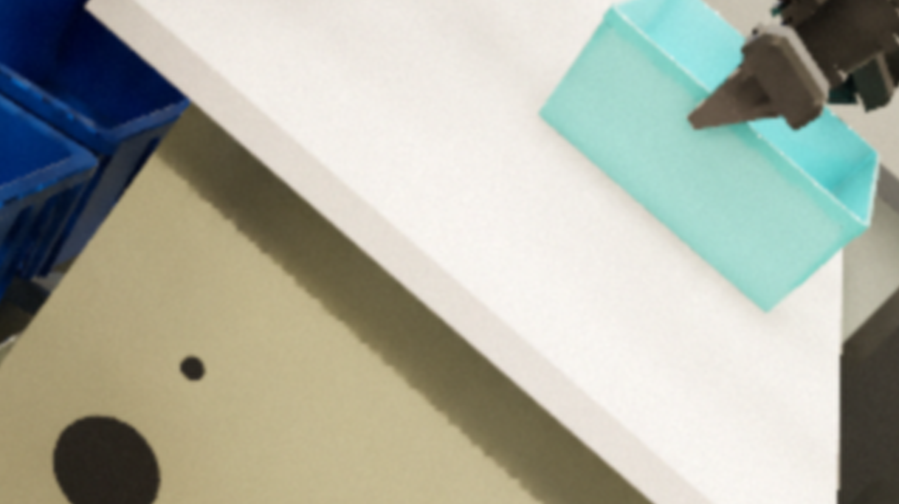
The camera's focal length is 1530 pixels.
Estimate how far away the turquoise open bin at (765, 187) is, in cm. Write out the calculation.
Physical size ≈ 22.6 cm
Opposite edges: (591, 32), (842, 250)
Apparent size = √((842 - 591)² + (250 - 32)²) = 332 px
Depth = focal length × physical size / apparent size = 1530 × 22.6 / 332 = 104.2 cm
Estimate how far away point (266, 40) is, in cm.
84.3
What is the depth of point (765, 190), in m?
1.04
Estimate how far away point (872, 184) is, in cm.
116.7
